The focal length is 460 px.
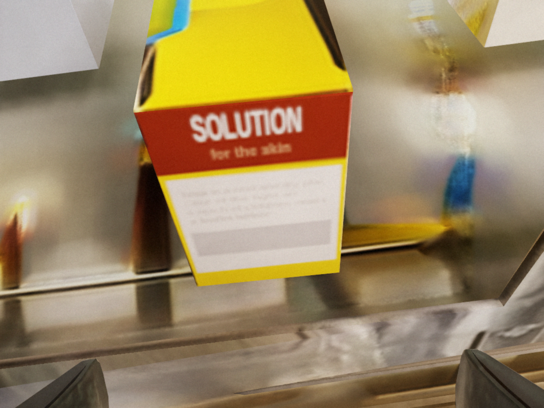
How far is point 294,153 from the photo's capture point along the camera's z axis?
0.12m

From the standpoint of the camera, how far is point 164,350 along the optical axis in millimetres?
164

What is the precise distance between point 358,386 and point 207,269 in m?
0.10

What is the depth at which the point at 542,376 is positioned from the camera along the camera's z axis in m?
0.23

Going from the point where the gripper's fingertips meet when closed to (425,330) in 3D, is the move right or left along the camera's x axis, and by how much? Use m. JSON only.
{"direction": "right", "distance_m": 0.056}

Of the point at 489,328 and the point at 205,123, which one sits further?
the point at 489,328

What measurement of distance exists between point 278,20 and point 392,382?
164mm

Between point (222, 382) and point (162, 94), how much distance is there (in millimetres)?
120

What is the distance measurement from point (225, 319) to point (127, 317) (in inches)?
1.86

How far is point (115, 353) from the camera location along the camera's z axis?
0.17 metres

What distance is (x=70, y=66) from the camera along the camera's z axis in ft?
0.92

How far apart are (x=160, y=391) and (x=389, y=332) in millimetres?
92

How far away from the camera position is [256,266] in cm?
16.5

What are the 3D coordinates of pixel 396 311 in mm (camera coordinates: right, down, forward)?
(46, 40, 169)

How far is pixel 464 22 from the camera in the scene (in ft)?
0.95

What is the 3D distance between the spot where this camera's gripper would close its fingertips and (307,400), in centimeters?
13.0

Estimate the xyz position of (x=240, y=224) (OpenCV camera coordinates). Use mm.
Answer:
(-10, 7, 146)

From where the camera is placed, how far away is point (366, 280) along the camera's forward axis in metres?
0.22

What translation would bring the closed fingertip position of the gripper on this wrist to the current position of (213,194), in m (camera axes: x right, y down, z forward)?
(-0.018, -0.039, 0.040)

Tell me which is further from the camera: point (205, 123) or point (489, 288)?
point (489, 288)

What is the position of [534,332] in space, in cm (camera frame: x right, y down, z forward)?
(10.8, 5.3, 18.8)

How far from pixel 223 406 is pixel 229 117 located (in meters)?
0.14

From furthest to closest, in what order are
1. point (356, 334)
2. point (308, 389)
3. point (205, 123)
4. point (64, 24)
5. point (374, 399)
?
1. point (64, 24)
2. point (374, 399)
3. point (308, 389)
4. point (356, 334)
5. point (205, 123)

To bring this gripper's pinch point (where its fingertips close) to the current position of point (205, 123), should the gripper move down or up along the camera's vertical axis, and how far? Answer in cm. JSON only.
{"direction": "up", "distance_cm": 5.7}

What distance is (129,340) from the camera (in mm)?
211

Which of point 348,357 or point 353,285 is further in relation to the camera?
point 353,285

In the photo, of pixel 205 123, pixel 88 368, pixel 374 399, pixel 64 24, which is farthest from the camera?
pixel 64 24
